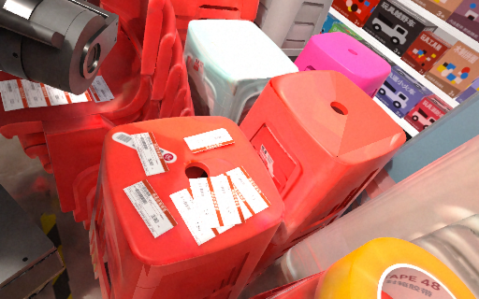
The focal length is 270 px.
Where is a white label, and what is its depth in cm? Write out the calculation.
Pixel: (226, 206)
Endpoints: (221, 176), (235, 224)
Apparent size = √((235 - 221)² + (224 - 176)²) = 50 px
True size ≈ 9.0 cm
Distance = focal length · true size / apparent size = 270 · 9.0 / 50 = 48.6 cm
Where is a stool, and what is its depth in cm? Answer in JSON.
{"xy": [290, 99], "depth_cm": 59.3}
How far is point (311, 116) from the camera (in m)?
0.575
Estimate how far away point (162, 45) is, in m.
0.529
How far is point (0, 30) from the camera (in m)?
0.205
